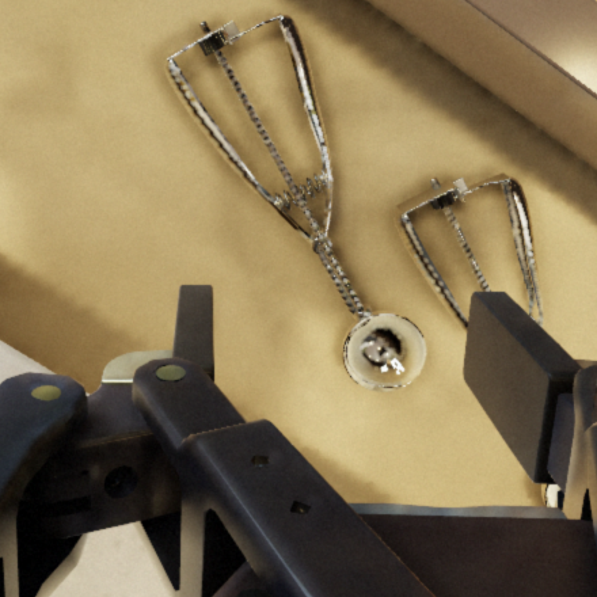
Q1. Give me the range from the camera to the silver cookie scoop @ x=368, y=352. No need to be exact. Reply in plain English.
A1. I'd say 41 cm.

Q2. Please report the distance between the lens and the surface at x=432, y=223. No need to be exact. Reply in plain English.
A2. Its depth is about 39 cm.

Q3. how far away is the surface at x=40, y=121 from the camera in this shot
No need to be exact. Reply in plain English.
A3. I'd say 35 cm.

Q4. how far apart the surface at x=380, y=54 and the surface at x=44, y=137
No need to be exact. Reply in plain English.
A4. It comes to 17 cm.

